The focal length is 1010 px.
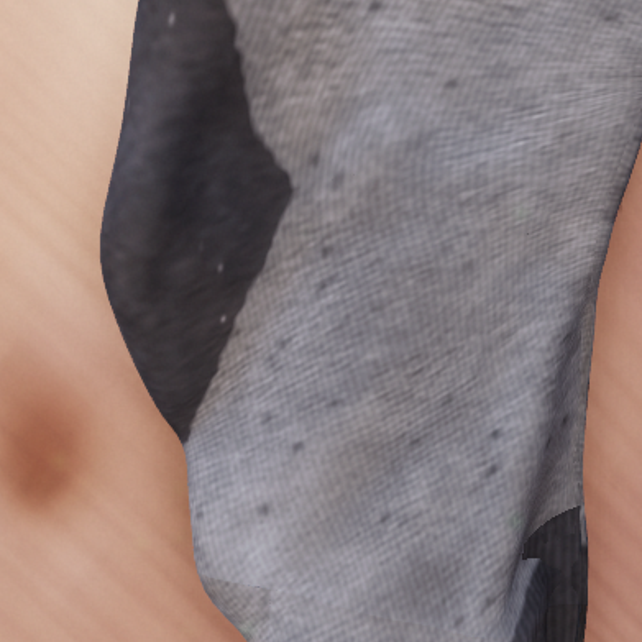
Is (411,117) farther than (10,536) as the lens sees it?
No

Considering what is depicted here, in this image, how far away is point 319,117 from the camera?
0.161m

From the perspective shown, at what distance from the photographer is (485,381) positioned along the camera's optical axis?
16.1cm

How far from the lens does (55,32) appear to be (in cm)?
17.9

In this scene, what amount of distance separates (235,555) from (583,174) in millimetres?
83

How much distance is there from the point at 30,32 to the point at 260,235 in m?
0.053

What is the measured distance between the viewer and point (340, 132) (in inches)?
6.32

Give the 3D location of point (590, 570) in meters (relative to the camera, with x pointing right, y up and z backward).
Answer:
(0.049, -0.045, -0.177)

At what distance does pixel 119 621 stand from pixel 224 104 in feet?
0.311

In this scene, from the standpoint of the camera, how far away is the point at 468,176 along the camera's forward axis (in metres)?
0.158

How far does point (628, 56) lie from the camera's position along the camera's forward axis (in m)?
0.159

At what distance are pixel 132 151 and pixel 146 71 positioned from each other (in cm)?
1.1

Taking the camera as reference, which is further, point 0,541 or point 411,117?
point 0,541

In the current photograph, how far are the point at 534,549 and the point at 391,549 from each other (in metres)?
0.027

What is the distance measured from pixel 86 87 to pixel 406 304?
66mm

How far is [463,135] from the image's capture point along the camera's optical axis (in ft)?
0.523

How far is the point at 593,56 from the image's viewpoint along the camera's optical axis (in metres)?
0.159

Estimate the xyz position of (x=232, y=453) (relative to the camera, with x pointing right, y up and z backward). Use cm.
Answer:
(-1.5, -2.2, -16.8)

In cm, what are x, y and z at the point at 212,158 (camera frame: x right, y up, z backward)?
(-1.6, 2.4, -15.8)

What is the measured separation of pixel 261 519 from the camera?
0.164 meters
